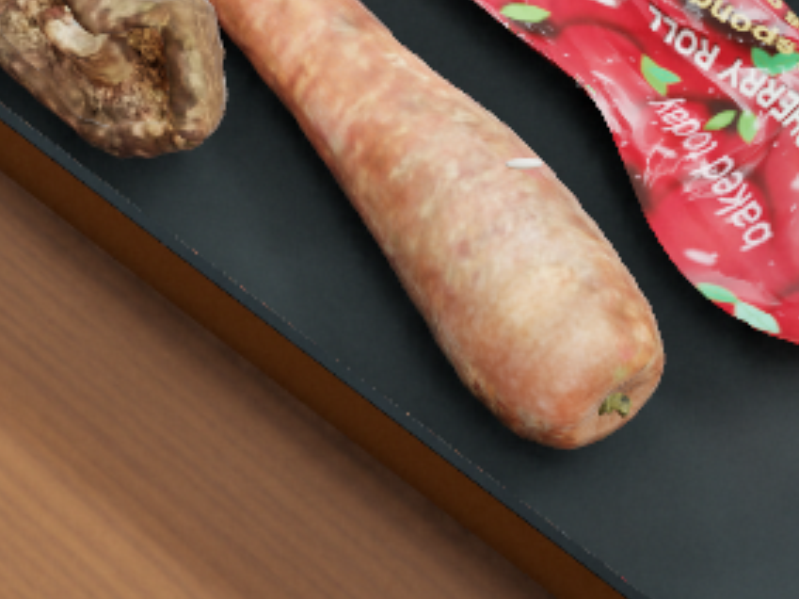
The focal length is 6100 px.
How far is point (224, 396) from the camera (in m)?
1.045
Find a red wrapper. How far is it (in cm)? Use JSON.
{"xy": [758, 230], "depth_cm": 104.2}
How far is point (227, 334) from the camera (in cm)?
103.7
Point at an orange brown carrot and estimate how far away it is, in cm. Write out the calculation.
Position in the image: (464, 221)
Edge pixels: (342, 191), (475, 102)
Size in pixels = sqrt((475 - 342)^2 + (191 - 102)^2) = 160 px
Real size ≈ 2.7 cm
Distance from the camera = focal length * real size / size in pixels = 6100 * 2.7 / 160 = 102.9 cm
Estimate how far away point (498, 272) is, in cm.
101.8
